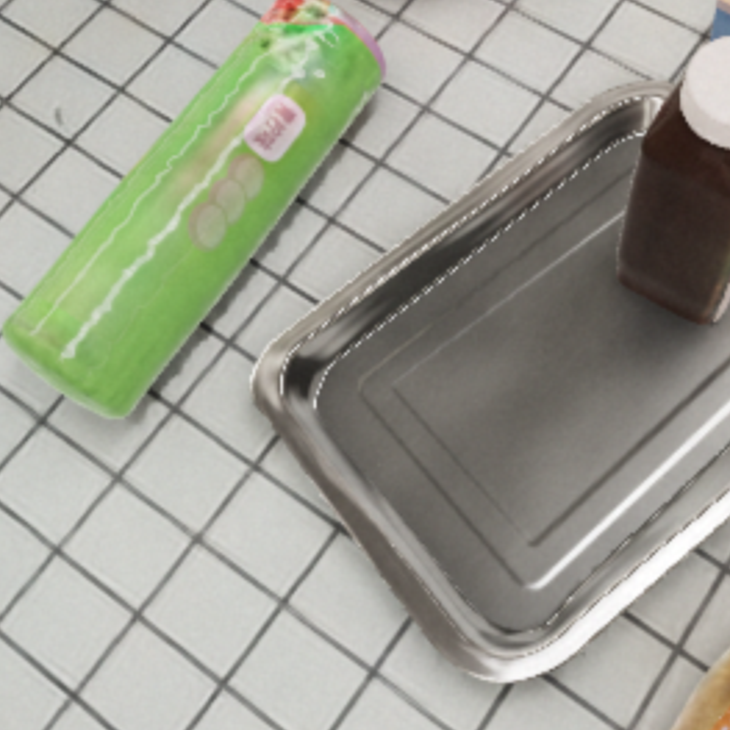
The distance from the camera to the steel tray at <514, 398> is 56.1 centimetres.
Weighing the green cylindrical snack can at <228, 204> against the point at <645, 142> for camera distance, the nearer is the point at <645, 142>.
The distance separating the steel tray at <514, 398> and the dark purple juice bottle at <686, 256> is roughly 10.3 centimetres.
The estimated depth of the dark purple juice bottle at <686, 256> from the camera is 50.6 centimetres.
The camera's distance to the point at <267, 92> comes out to 56.6 centimetres.
